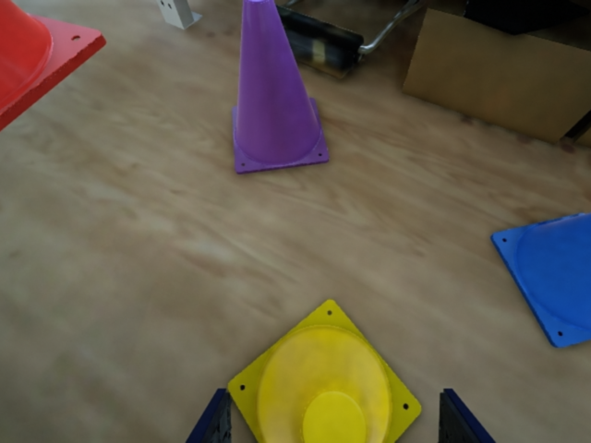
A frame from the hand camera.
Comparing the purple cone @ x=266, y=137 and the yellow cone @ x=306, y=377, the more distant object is the purple cone.
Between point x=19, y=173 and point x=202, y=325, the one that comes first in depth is point x=202, y=325.
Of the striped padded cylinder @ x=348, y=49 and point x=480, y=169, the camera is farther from the striped padded cylinder @ x=348, y=49.
